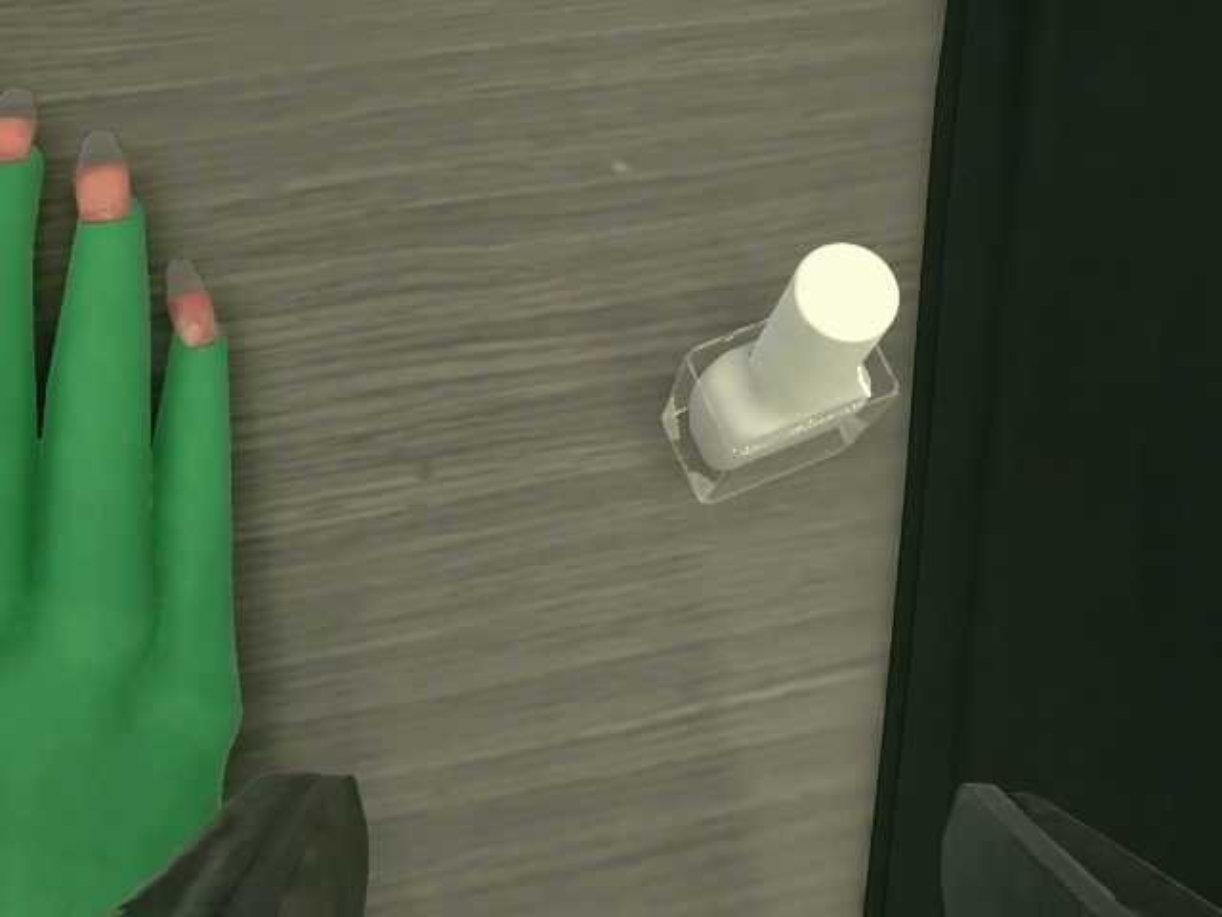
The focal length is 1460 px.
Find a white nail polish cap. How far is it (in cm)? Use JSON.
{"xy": [858, 287], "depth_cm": 21.2}
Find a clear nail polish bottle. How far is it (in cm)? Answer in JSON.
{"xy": [718, 400], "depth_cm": 23.9}
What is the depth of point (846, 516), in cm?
26.8
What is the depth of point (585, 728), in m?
0.251
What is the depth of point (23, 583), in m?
0.220
